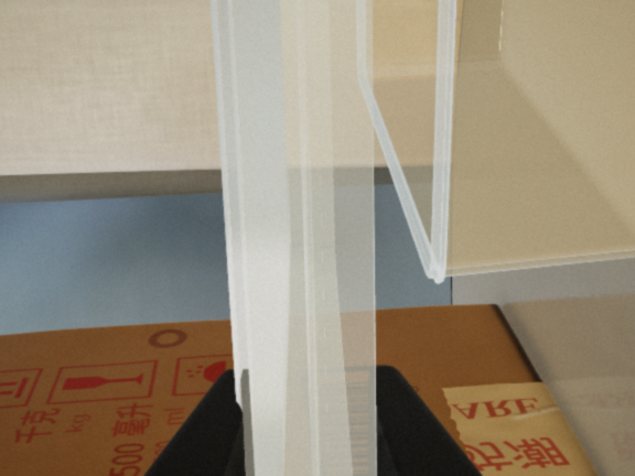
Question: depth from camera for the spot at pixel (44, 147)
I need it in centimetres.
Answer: around 48.8 centimetres

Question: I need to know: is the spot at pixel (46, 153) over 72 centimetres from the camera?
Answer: no

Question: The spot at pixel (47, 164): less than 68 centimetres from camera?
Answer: yes

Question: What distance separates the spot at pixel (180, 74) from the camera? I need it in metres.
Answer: around 0.476 metres

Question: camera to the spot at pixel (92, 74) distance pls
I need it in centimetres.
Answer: around 47.0 centimetres

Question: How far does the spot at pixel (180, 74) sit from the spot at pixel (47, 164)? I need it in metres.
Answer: around 0.083 metres

